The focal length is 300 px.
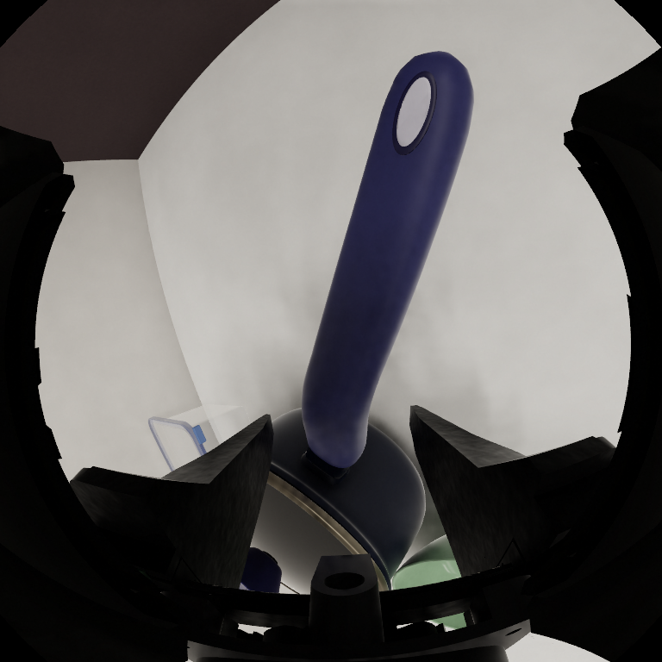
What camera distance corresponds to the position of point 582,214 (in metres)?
0.100

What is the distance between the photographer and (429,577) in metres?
0.182

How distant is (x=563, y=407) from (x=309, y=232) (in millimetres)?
190

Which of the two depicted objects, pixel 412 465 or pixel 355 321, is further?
pixel 412 465

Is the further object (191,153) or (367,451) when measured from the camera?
(191,153)

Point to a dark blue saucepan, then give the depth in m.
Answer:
(343,386), 0.086 m

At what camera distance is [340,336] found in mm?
81

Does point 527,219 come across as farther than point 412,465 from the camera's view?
No

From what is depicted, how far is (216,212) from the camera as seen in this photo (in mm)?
235

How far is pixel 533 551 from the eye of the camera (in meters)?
0.038

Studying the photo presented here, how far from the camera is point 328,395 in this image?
90 mm

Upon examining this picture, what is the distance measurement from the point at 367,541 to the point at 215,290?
23.6 cm

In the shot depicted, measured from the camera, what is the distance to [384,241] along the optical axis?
0.066 metres

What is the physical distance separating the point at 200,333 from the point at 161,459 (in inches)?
6.24

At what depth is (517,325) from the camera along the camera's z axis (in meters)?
0.135

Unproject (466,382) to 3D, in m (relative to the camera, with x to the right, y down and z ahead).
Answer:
(0.078, 0.030, 0.159)

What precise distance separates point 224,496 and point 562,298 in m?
0.165

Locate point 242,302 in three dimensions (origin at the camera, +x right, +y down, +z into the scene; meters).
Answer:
(-0.075, -0.024, 0.246)
